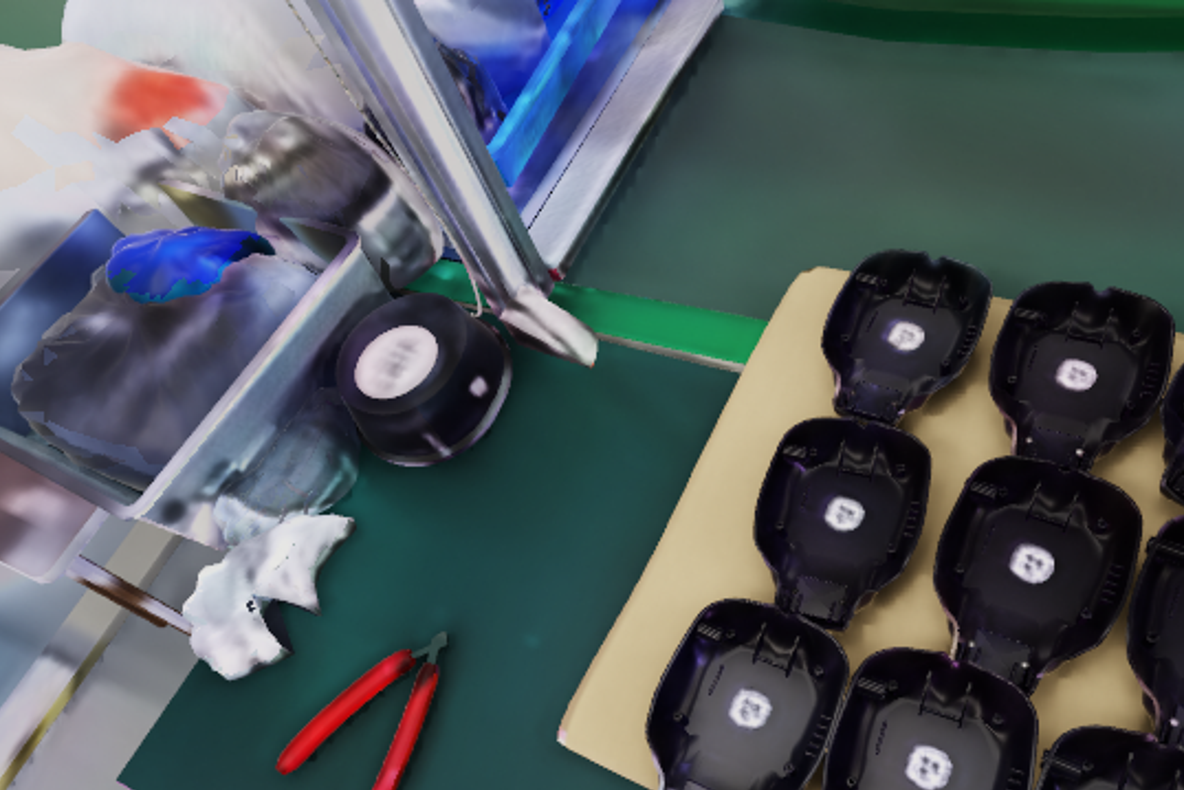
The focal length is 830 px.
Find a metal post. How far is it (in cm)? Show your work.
Position in the image: (428, 128)
Endpoints: (402, 163), (472, 121)
Span in the image = sqrt((472 - 402)^2 + (163 - 121)^2) = 82 px
Actual span ≈ 5.0 cm
Depth = focal length * actual span / span in the image = 830 * 5.0 / 82 = 50.6 cm
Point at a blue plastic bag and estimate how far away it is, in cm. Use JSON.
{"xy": [179, 267], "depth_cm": 60.2}
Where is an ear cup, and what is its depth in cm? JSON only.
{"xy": [1031, 562], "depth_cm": 44.9}
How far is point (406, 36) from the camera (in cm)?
45.5
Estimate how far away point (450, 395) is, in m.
0.560
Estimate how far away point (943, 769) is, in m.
0.411
